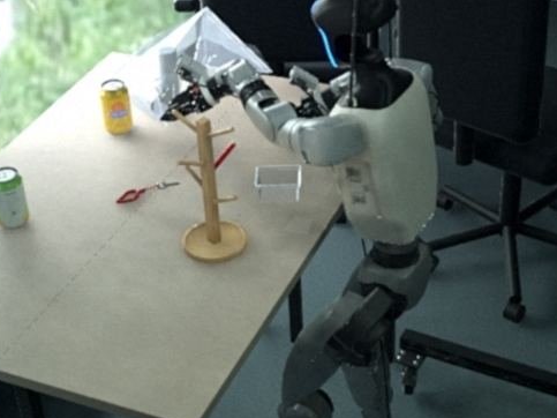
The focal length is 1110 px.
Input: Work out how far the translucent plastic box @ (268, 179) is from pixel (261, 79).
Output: The Euclidean distance from the translucent plastic box @ (268, 179) to pixel (261, 79) measures 0.24 m.
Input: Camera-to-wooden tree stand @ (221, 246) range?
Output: The z-distance from the camera to the wooden tree stand @ (221, 246) is 2.09 m.
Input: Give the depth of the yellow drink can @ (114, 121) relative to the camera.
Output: The camera is separated from the yellow drink can @ (114, 121) by 2.45 m.
